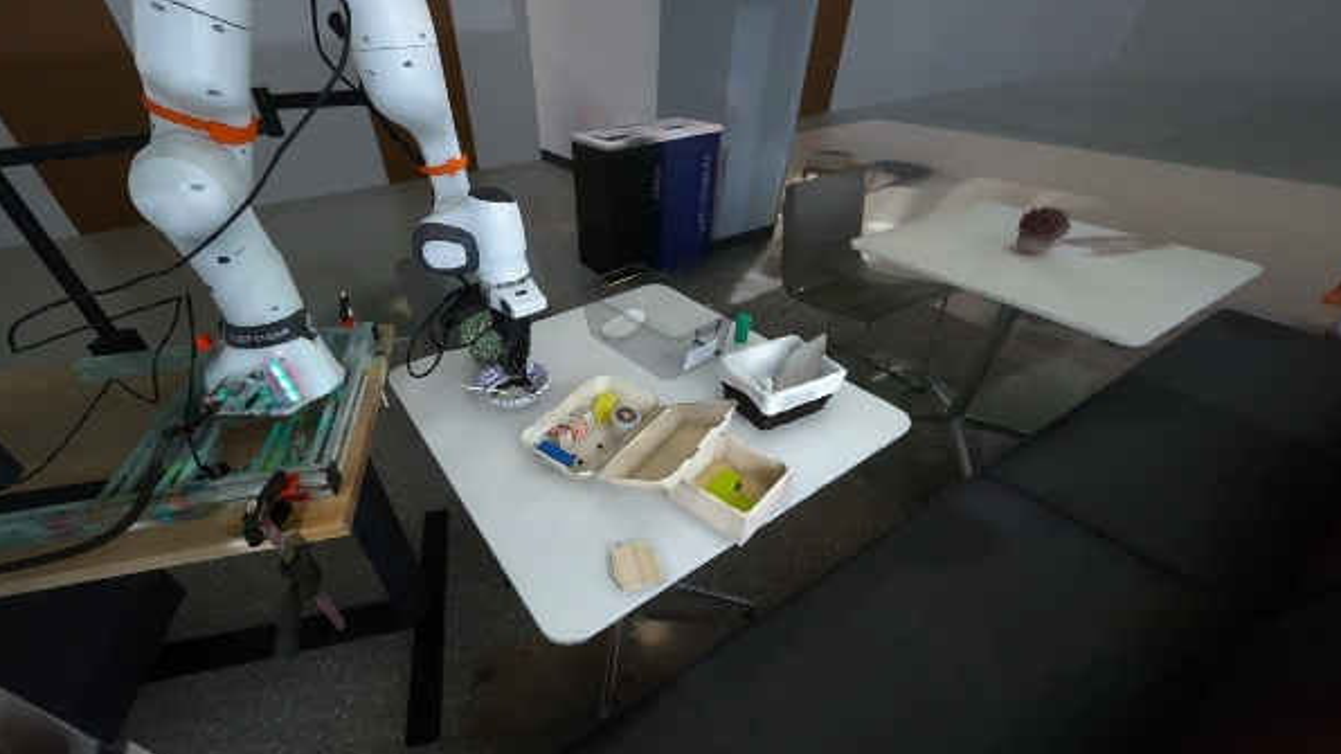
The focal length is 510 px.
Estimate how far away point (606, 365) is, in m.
1.090
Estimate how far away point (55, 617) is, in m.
1.219
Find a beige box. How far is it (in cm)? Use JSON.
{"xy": [754, 464], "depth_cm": 79.9}
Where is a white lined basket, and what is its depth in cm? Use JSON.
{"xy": [739, 374], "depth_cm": 89.5}
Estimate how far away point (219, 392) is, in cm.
76.1
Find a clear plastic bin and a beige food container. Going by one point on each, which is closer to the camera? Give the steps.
Clear plastic bin: pixel (671, 340), depth ~ 93.9 cm
Beige food container: pixel (669, 453), depth ~ 79.9 cm
Compare the depths: 79.9 < 93.9
Answer: beige food container
